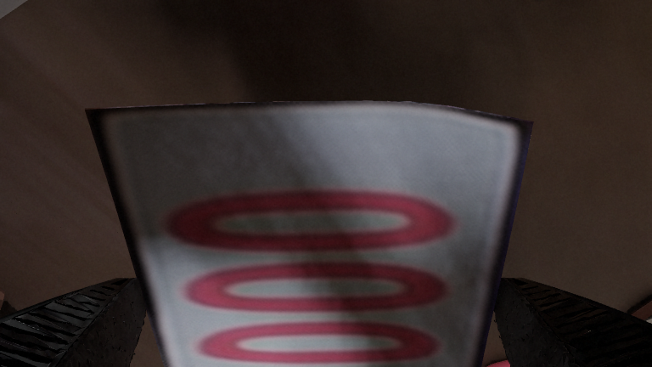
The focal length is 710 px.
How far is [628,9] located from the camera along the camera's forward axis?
263 millimetres

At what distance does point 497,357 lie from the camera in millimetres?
411

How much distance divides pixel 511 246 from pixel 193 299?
214 millimetres

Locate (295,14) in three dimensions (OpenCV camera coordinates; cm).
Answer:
(-1.1, -6.3, 26.4)

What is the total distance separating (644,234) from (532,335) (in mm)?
228

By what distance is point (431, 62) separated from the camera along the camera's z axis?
0.278 meters

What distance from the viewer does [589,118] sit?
29.6 cm

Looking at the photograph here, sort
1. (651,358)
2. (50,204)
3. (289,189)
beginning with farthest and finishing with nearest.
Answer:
(50,204)
(289,189)
(651,358)

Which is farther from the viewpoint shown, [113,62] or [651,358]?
[113,62]

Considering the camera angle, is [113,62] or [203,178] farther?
[113,62]

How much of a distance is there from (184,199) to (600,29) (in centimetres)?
18.8

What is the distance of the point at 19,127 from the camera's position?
299 millimetres

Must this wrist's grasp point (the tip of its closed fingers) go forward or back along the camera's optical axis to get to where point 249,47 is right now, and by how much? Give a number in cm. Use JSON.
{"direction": "forward", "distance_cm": 8.8}

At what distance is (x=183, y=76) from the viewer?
0.282 meters

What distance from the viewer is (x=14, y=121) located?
0.973 ft

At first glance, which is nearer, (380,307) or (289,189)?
(289,189)

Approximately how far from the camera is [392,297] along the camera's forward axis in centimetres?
17.4

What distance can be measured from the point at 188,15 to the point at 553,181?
6.86 inches

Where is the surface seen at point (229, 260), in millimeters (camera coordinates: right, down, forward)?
(-22, 18, 164)

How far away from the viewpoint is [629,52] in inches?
10.82

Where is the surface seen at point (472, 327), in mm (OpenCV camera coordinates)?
(37, 36, 178)

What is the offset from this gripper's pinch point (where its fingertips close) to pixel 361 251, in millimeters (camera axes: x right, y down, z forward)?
(10, -6, -22)

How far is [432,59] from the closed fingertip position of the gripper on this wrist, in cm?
12.3

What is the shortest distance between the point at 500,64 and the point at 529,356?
0.517ft

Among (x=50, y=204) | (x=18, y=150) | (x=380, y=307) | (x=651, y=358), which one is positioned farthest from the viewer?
(x=50, y=204)

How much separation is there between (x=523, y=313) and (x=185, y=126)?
8.0 cm

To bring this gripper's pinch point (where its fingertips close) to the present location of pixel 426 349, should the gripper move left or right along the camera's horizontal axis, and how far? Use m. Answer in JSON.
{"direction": "right", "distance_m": 0.028}
